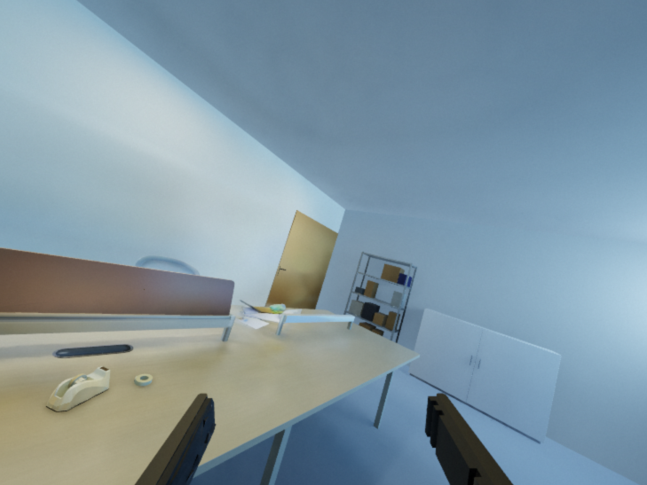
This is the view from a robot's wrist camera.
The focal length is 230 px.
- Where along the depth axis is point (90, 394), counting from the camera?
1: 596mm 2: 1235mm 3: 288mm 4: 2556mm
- 1: 596mm
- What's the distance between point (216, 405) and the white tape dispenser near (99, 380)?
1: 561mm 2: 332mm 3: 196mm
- 2: 332mm
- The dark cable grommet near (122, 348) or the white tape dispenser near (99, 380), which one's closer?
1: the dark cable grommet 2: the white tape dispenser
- 2: the white tape dispenser
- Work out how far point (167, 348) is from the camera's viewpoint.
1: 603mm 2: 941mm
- 2: 941mm
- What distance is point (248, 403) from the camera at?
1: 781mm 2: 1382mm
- 1: 781mm
